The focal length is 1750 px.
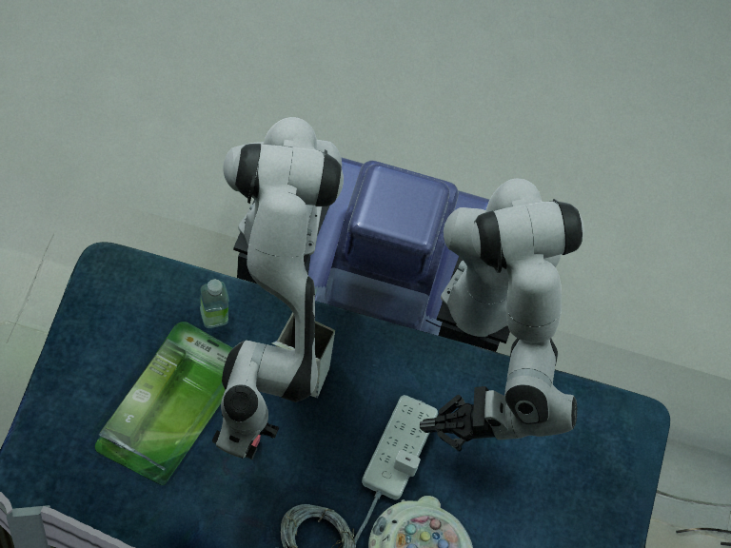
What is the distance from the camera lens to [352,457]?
3.88 metres

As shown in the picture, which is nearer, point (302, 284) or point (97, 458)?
point (302, 284)

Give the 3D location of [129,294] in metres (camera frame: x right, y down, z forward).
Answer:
(-0.539, 0.047, 4.009)

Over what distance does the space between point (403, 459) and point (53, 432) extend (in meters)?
0.77

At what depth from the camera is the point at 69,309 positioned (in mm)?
3978

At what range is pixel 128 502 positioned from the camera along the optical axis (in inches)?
148.88

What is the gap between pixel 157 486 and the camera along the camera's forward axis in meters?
3.80

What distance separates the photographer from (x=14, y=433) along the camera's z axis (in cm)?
383.1

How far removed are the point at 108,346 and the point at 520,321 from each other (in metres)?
1.02

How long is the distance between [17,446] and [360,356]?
2.589 feet

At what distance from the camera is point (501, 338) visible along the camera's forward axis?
158.57 inches

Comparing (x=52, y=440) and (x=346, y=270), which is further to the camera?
(x=346, y=270)

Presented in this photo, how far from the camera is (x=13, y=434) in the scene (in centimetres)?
383.0

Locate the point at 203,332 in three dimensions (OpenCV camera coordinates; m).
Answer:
(-0.369, 0.133, 3.979)

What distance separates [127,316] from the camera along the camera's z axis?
13.068 feet

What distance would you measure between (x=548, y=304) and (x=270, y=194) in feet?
1.91

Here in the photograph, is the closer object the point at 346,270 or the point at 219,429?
the point at 219,429
